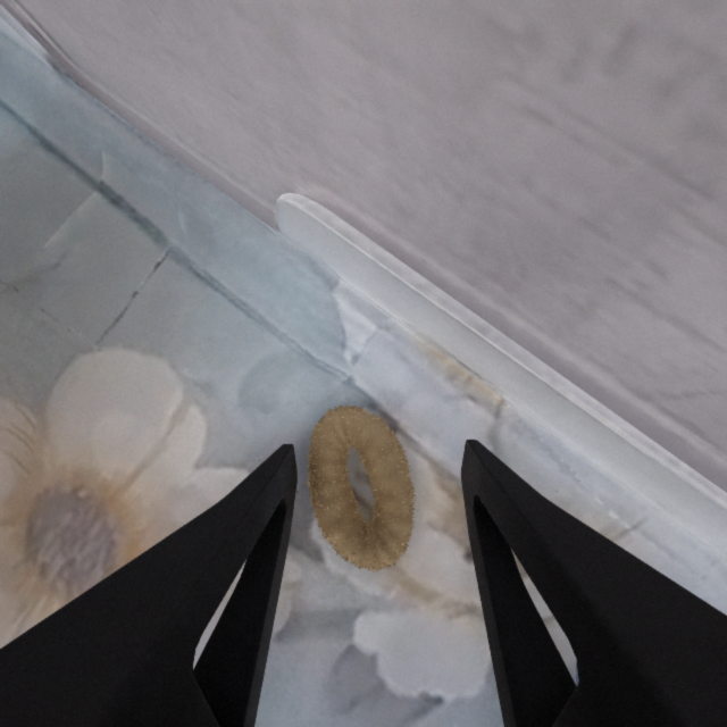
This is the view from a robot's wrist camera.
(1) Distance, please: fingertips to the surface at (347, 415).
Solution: About 0.016 meters.
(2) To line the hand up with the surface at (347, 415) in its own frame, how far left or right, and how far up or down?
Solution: Left by 0.009 meters, then up by 0.010 meters.
